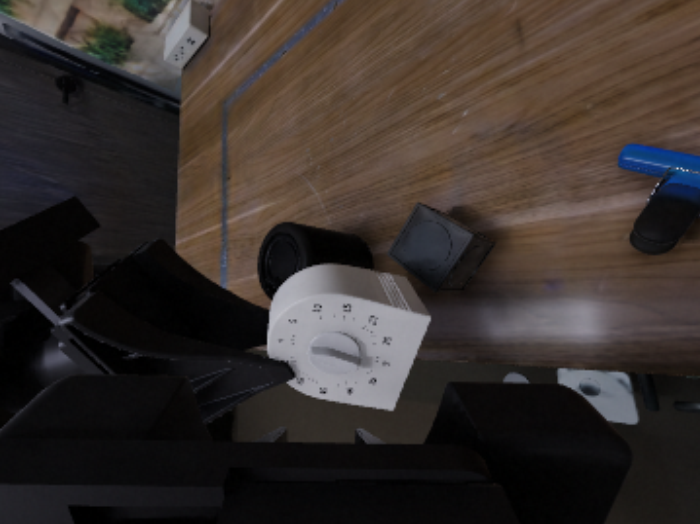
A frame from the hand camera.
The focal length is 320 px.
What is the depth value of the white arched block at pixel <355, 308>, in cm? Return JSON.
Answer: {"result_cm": 18.0}
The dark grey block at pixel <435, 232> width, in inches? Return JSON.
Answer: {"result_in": 2.9}
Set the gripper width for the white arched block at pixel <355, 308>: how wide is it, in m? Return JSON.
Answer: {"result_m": 0.088}
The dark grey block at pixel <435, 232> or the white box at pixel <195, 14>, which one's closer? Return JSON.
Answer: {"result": "dark grey block"}
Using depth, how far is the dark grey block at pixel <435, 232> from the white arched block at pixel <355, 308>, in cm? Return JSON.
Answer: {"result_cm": 11.2}
